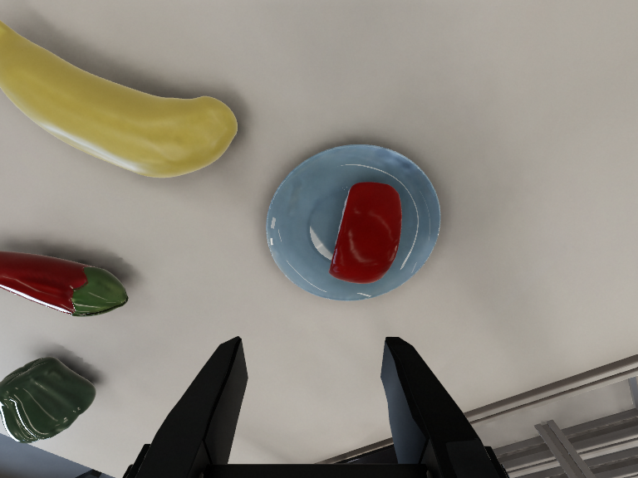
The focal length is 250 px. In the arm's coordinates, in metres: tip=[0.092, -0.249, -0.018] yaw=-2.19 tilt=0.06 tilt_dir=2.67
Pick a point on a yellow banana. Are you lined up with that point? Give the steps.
Yellow banana: pixel (55, 95)
Going straight down, the gripper lands at: (317, 270)
Error right in the picture ≈ -0.091 m
Error up in the picture ≈ 0.095 m
Picture right, in the arm's axes = (cos(yaw), sin(yaw)) = (cos(-2.19), sin(-2.19)) = (-0.580, -0.814)
Picture up, in the arm's axes = (-sin(yaw), cos(yaw)) = (0.814, -0.580)
Move = error right * picture right + error up * picture up = -0.091 * (-0.580, -0.814) + 0.095 * (0.814, -0.580) = (0.130, 0.019) m
Goal = tip + move = (0.092, -0.249) + (0.130, 0.019) = (0.222, -0.230) m
Length of the move = sqrt(0.130^2 + 0.019^2) = 0.131 m
Lined up (within 0.02 m)? 0.131 >= 0.02, so no
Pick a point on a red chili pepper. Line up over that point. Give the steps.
Red chili pepper: pixel (105, 295)
Going straight down, the gripper lands at: (317, 270)
Error right in the picture ≈ -0.118 m
Error up in the picture ≈ -0.003 m
Picture right, in the arm's axes = (cos(yaw), sin(yaw)) = (cos(-2.19), sin(-2.19)) = (-0.580, -0.814)
Picture up, in the arm's axes = (-sin(yaw), cos(yaw)) = (0.814, -0.580)
Move = error right * picture right + error up * picture up = -0.118 * (-0.580, -0.814) + (-0.003) * (0.814, -0.580) = (0.066, 0.098) m
Goal = tip + move = (0.092, -0.249) + (0.066, 0.098) = (0.158, -0.151) m
Length of the move = sqrt(0.066^2 + 0.098^2) = 0.118 m
Lined up before the move (within 0.02 m)? 0.118 >= 0.02, so no
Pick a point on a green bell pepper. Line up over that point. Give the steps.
Green bell pepper: pixel (56, 405)
Going straight down, the gripper lands at: (317, 270)
Error right in the picture ≈ -0.185 m
Error up in the picture ≈ -0.097 m
Picture right, in the arm's axes = (cos(yaw), sin(yaw)) = (cos(-2.19), sin(-2.19)) = (-0.580, -0.814)
Picture up, in the arm's axes = (-sin(yaw), cos(yaw)) = (0.814, -0.580)
Move = error right * picture right + error up * picture up = -0.185 * (-0.580, -0.814) + (-0.097) * (0.814, -0.580) = (0.028, 0.207) m
Goal = tip + move = (0.092, -0.249) + (0.028, 0.207) = (0.120, -0.042) m
Length of the move = sqrt(0.028^2 + 0.207^2) = 0.209 m
Lined up before the move (within 0.02 m)? 0.209 >= 0.02, so no
